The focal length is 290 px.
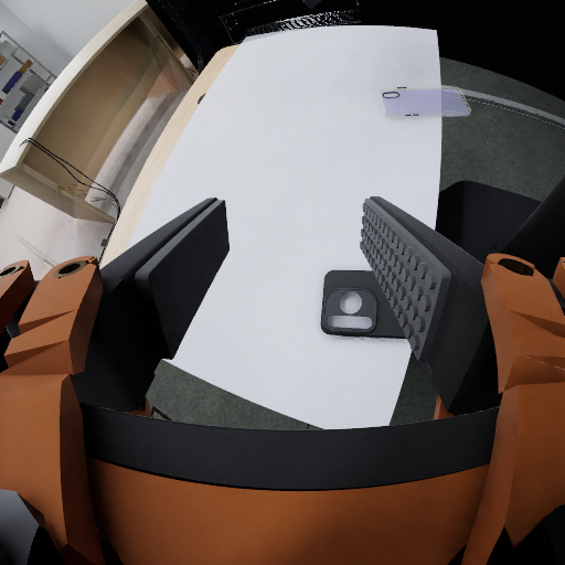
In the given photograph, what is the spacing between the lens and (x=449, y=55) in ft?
3.70

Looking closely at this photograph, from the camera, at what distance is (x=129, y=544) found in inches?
0.43

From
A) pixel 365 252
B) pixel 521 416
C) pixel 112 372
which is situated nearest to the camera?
pixel 521 416

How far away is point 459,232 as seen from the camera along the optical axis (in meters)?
0.57

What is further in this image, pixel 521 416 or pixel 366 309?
pixel 366 309

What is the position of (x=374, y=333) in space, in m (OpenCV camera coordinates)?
(0.103, 0.058, 0.313)

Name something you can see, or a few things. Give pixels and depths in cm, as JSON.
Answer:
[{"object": "black phone case", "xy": [343, 283], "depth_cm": 33.9}, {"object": "translucent lavender phone case", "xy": [436, 103], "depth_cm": 37.1}]

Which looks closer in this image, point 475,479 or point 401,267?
point 475,479

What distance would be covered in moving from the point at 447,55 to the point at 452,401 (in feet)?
6.44

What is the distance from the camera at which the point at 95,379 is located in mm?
41

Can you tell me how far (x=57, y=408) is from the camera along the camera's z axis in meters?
0.01

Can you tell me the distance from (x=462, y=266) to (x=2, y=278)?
8.3cm

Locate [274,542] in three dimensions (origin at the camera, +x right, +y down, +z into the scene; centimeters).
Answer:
(0.0, 1.5, 1.2)

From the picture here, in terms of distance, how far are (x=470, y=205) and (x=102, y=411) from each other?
746mm

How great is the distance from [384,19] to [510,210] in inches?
54.25

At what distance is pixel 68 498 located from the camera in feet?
0.03

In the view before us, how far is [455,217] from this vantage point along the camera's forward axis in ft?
1.91

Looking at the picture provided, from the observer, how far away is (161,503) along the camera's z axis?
14 mm
